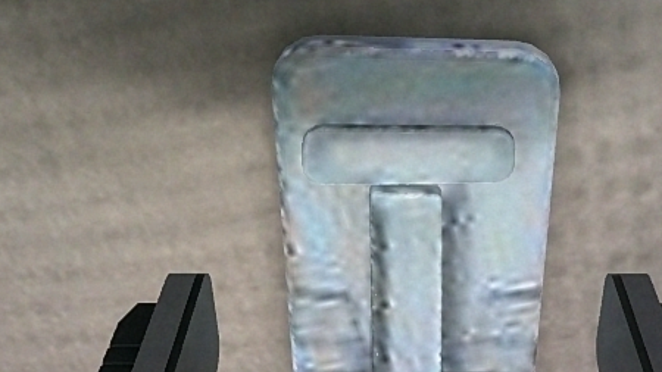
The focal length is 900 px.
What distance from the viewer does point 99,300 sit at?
254 millimetres

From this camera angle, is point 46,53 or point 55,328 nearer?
point 46,53

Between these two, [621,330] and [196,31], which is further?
[196,31]

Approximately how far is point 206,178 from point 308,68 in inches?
1.80

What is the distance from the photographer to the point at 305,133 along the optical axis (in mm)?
211

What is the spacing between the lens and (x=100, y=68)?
216 mm

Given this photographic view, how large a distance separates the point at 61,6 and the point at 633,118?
0.137m

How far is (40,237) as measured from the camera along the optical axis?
244 millimetres

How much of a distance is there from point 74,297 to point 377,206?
94mm

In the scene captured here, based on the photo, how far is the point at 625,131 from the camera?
215 mm

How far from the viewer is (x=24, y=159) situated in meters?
0.231

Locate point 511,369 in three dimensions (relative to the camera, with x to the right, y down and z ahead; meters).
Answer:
(0.050, 0.051, 0.247)

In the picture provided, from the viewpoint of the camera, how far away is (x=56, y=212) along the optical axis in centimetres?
23.9

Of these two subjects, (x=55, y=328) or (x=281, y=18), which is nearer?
(x=281, y=18)

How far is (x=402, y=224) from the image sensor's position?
21.7 cm

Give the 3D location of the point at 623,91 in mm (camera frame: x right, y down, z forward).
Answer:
(70, -22, 209)

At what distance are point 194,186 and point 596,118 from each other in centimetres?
10.2
